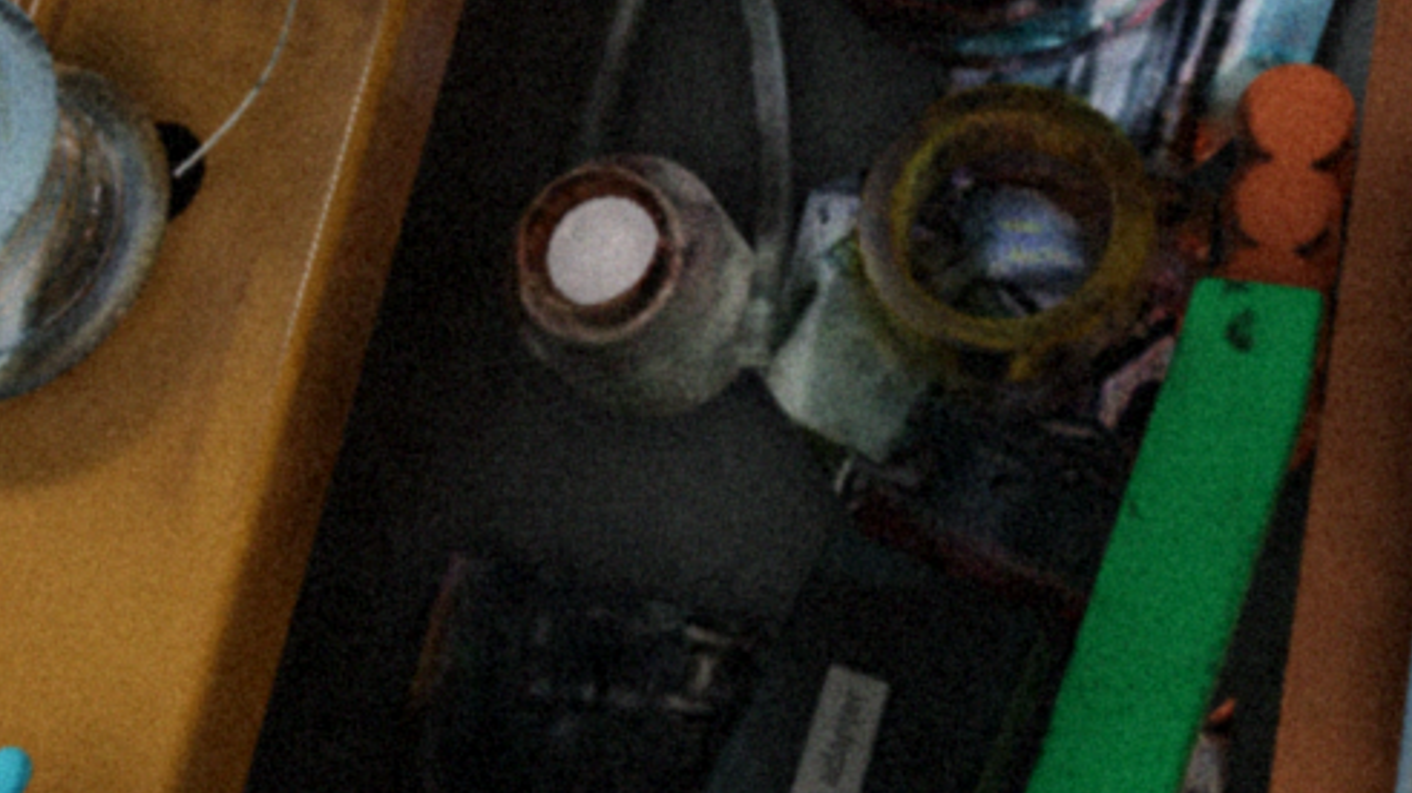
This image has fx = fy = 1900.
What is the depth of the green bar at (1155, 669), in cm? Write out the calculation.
Actual span ~ 2.3 cm
Edges: (1076, 643), (1213, 689)
Span in pixels = sqrt((1213 - 1076)**2 + (689 - 643)**2) = 145 px
Distance = focal length * actual span / span in pixels = 1900 * 2.3 / 145 = 30.1 cm
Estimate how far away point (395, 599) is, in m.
0.398
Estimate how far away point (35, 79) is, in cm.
26.1
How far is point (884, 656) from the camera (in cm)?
31.9
